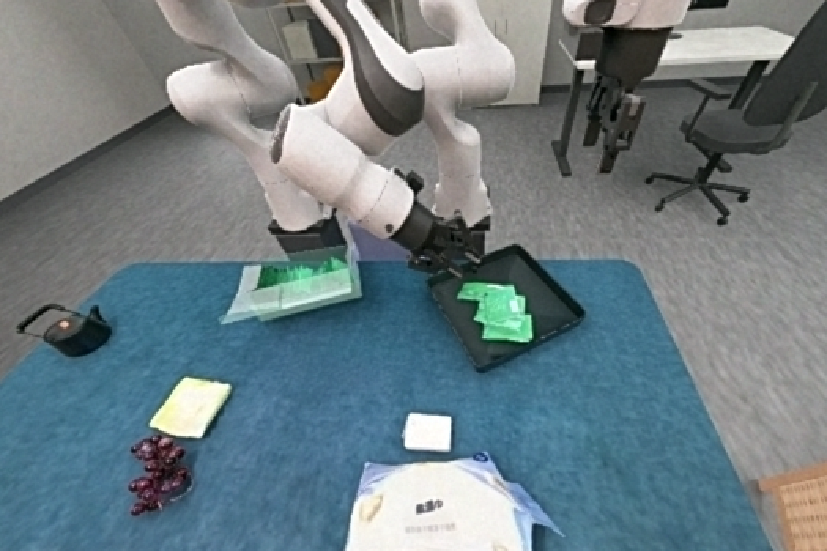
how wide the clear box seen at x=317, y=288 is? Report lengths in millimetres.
139
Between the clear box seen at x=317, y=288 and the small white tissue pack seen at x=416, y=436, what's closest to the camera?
small white tissue pack
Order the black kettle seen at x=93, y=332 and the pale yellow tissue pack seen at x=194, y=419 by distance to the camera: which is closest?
pale yellow tissue pack
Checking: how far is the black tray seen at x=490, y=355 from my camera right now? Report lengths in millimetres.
623
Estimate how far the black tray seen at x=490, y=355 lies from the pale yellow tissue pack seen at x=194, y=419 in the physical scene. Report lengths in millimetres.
559
